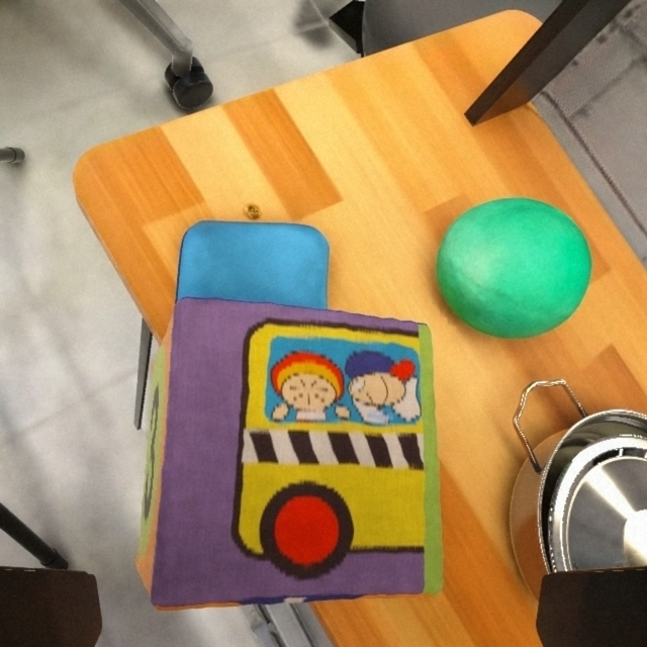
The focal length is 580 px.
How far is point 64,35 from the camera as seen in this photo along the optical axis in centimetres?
90.0

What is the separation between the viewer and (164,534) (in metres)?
0.135

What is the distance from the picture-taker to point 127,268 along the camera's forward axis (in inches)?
9.20

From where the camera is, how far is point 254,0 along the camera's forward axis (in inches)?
40.83

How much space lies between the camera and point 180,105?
35.72 inches

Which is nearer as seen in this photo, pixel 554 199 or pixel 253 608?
pixel 554 199

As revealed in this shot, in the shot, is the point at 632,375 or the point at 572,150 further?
the point at 572,150

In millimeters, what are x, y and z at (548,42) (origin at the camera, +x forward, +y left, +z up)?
(261, -101, 126)

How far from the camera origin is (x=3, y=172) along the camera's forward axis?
2.650 feet

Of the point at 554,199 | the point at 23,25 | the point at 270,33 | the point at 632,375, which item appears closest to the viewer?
the point at 632,375

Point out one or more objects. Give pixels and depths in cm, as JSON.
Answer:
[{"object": "colorful printed cube", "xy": [319, 431], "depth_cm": 15.4}, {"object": "chair", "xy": [184, 88], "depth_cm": 87.6}, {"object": "green ball", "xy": [482, 258], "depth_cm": 23.0}]

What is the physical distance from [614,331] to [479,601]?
6.09 inches

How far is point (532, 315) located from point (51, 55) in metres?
0.913

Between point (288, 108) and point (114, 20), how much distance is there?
82.3 cm

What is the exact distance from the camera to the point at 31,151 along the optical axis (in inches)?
32.65

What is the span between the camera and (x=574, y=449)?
0.272 metres

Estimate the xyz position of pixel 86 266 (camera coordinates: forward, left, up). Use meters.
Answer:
(0.804, 0.328, 0.079)

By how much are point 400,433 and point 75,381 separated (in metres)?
0.687
